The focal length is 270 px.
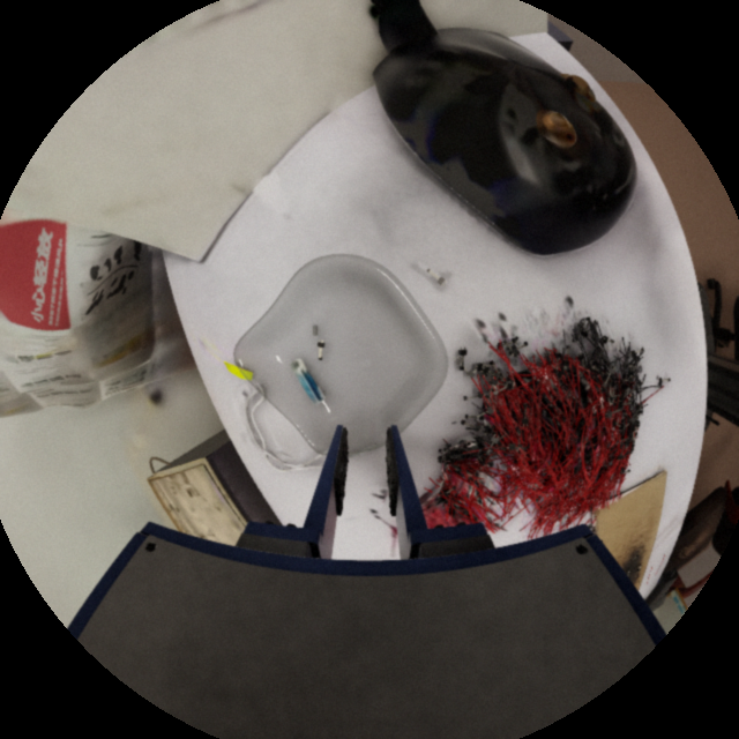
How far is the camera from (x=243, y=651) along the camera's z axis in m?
0.032

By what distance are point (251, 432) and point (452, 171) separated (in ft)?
1.050

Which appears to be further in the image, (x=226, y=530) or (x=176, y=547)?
(x=226, y=530)

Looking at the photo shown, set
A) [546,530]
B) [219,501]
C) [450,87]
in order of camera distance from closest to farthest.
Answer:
[450,87] < [546,530] < [219,501]

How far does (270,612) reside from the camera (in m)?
0.044

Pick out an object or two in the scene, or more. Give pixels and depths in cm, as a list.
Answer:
- black fan (514, 131): 11.6 cm
- tan rectangular board (629, 514): 19.6 cm
- translucent grey tray (401, 377): 23.4 cm

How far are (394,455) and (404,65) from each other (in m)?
0.293

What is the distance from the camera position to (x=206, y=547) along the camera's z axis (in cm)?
6.0

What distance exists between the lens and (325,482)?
0.110 metres

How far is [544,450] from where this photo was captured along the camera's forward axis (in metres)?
0.204

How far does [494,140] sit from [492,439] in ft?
0.737

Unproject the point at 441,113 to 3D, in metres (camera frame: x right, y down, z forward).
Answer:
(0.053, -0.188, 0.135)

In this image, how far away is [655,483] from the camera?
0.179 meters

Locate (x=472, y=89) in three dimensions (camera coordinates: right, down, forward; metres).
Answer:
(0.074, -0.199, 0.112)

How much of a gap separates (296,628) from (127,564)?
0.183 ft

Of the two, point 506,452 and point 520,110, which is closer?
point 520,110

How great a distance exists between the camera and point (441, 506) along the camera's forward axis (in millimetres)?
251

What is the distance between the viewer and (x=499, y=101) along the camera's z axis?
108mm
